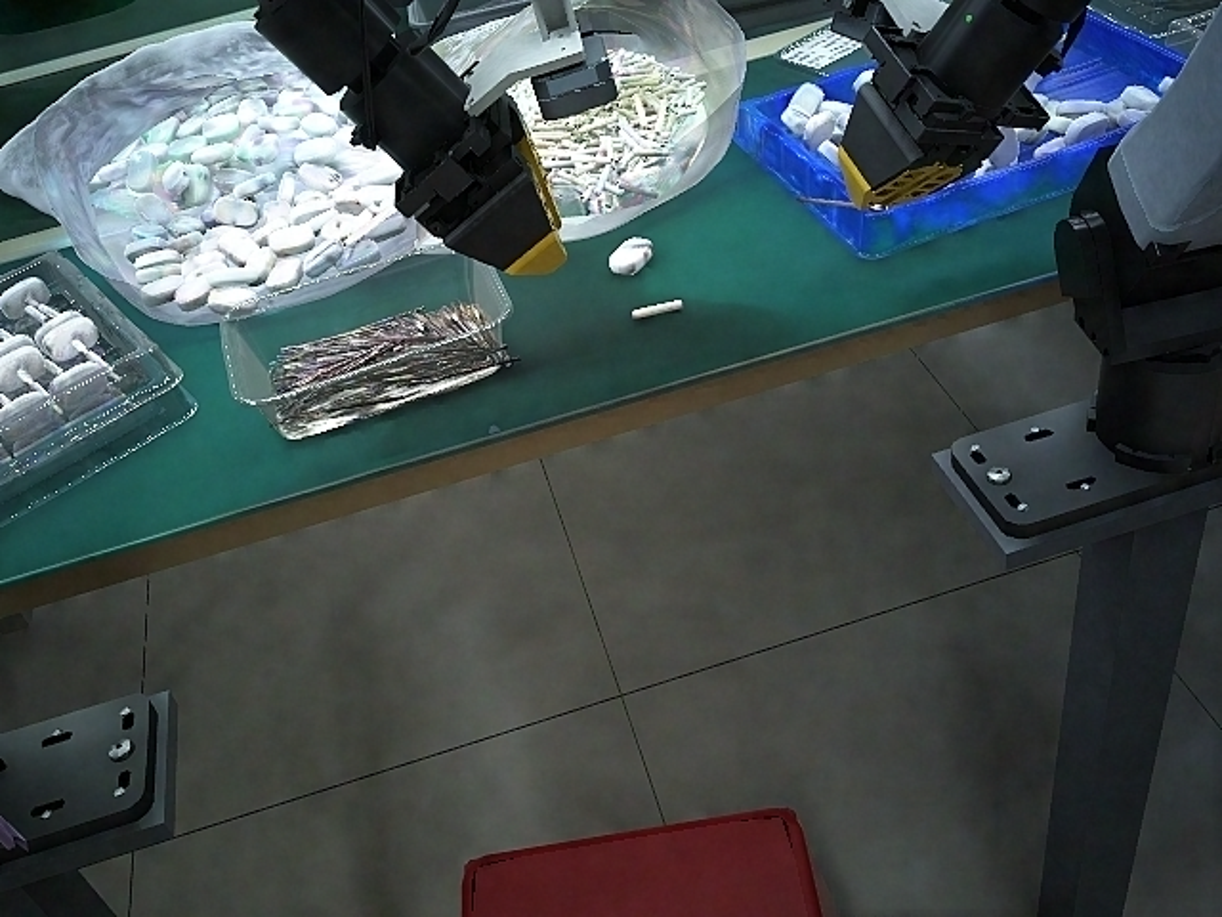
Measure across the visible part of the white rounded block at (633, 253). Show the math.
Real span ≈ 3.4 cm
Edges: (614, 273), (647, 240)
Span in pixels = √((647 − 614)² + (273 − 240)²) = 47 px
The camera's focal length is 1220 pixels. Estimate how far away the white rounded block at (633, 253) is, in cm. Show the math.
Depth = focal length × real span / span in pixels = 1220 × 3.4 / 47 = 88.3 cm
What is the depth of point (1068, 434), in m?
0.625
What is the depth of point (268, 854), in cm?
141.9
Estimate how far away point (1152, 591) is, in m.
0.666
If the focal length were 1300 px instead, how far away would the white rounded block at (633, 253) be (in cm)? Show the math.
Depth = focal length × real span / span in pixels = 1300 × 3.4 / 47 = 94.0 cm
